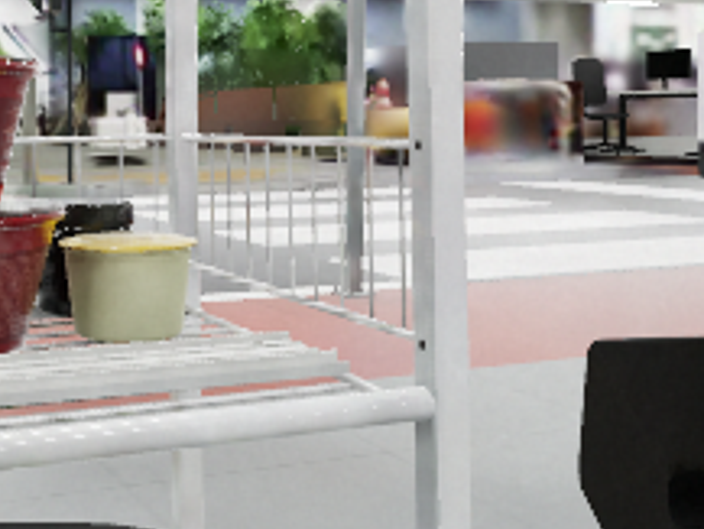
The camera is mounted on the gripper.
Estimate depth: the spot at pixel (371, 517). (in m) 1.329 m
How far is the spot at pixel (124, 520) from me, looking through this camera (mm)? 1257 mm
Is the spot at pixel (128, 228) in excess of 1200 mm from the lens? no
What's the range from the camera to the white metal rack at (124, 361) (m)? 0.414 m
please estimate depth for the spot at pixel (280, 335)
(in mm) 466 mm
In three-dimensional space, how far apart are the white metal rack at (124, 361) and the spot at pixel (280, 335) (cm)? 7.8 cm
